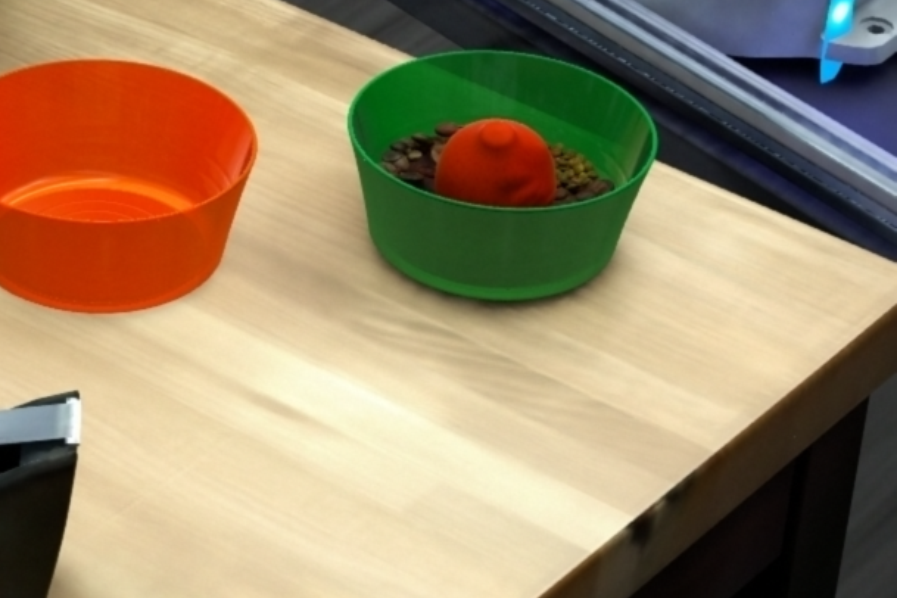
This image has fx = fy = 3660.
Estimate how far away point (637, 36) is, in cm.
173.1
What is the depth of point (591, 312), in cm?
139.1
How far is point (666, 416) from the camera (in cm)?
133.8
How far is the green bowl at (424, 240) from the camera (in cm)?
145.4
